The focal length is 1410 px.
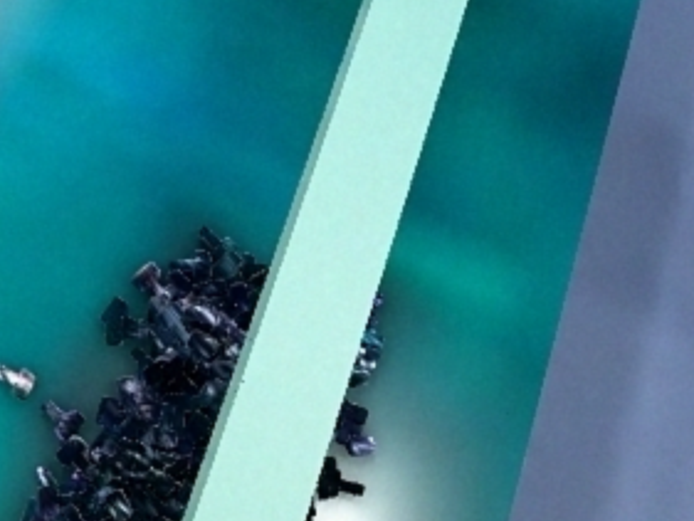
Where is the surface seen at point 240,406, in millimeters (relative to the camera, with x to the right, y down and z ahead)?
(-39, 53, 514)

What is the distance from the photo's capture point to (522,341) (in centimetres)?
143.7

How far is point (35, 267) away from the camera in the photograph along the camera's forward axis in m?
1.286

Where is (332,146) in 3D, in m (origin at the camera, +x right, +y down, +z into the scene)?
(-0.006, -0.045, 0.559)

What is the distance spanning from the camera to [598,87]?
156.0 cm

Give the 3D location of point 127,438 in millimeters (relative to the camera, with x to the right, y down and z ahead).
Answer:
(-195, 158, 1249)

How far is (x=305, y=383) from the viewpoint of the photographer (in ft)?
1.724

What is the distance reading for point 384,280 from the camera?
55.32 inches

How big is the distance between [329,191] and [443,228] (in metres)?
0.898

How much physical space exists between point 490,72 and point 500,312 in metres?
0.261

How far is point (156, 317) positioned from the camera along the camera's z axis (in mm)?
1272

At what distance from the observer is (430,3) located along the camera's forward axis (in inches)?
23.42

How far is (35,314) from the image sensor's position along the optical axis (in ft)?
4.175

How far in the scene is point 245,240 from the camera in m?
1.367
